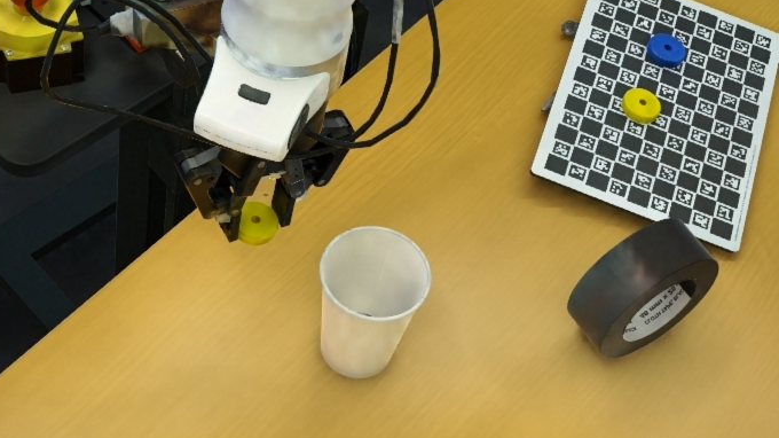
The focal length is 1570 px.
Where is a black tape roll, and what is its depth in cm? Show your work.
Position in the image: (673, 271)
Endpoints: (585, 333), (698, 242)
Apparent size = √((698 - 585)² + (333 - 242)²) = 145 px
Real size ≈ 11.9 cm
Distance = focal length × real size / apparent size = 1570 × 11.9 / 145 = 128.8 cm
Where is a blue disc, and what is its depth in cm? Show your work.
Position in the image: (659, 45)
Endpoints: (648, 41), (683, 59)
Apparent size = √((683 - 648)² + (59 - 41)²) = 39 px
Real size ≈ 3.8 cm
Distance = focal length × real size / apparent size = 1570 × 3.8 / 39 = 153.0 cm
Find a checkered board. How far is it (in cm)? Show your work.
Position in the image: (655, 161)
Endpoints: (563, 69), (760, 145)
Apparent size = √((760 - 563)² + (145 - 69)²) = 211 px
Real size ≈ 20.1 cm
Distance = focal length × real size / apparent size = 1570 × 20.1 / 211 = 149.6 cm
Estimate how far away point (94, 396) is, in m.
1.258
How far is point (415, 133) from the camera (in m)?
1.471
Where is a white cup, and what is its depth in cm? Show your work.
Position in the image: (374, 314)
Endpoints: (374, 226), (377, 373)
Apparent size = √((377 - 374)² + (373 - 226)²) = 147 px
Real size ≈ 12.6 cm
Distance = focal length × real size / apparent size = 1570 × 12.6 / 147 = 134.6 cm
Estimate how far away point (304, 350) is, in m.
1.310
